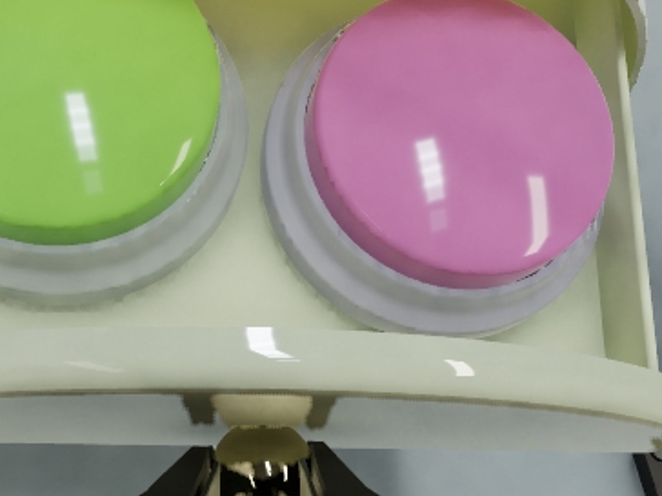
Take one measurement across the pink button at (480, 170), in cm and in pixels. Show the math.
True size ≈ 7.9 cm
Endpoints: (263, 127), (605, 196)
Apparent size = sqrt((605 - 263)^2 + (196 - 127)^2) = 349 px
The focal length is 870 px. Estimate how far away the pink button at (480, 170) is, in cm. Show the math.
Distance from the camera = focal length * true size / apparent size = 870 * 7.9 / 349 = 19.7 cm
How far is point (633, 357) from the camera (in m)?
0.203
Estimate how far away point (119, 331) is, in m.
0.130
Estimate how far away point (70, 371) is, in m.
0.130
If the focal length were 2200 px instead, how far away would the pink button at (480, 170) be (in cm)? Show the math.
Distance from the camera = focal length * true size / apparent size = 2200 * 7.9 / 349 = 49.8 cm
